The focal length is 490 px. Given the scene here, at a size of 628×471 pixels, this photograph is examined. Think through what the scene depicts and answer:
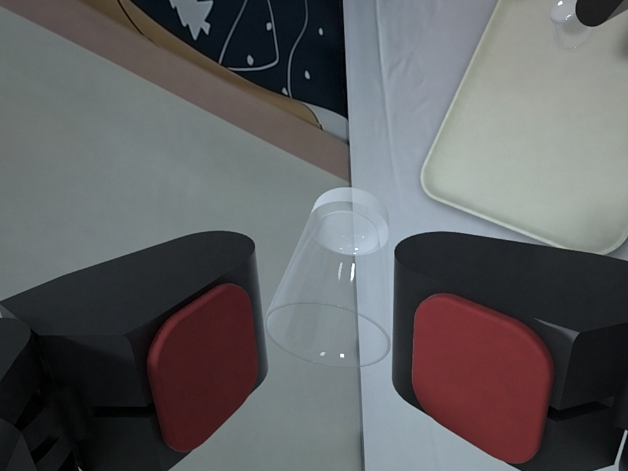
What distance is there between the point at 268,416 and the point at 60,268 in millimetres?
224

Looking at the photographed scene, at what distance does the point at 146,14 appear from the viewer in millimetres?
458

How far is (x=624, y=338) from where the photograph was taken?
88mm

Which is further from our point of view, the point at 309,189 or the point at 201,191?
the point at 309,189

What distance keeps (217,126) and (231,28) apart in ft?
0.465

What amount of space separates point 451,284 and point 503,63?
0.476 meters

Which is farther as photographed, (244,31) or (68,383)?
(244,31)

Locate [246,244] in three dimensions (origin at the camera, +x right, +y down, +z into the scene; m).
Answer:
(-0.017, 0.002, 0.124)

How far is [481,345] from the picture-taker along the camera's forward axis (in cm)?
9.6

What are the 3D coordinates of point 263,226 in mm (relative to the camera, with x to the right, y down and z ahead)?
(-50, -8, 477)

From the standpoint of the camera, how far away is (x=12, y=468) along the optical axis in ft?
0.215

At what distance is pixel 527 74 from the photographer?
1.595 ft

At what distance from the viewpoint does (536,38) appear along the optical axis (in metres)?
0.487

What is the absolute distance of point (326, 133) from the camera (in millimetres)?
587

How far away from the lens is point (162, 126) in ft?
1.337

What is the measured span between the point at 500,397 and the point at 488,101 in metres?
0.467

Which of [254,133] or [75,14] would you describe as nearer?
[75,14]
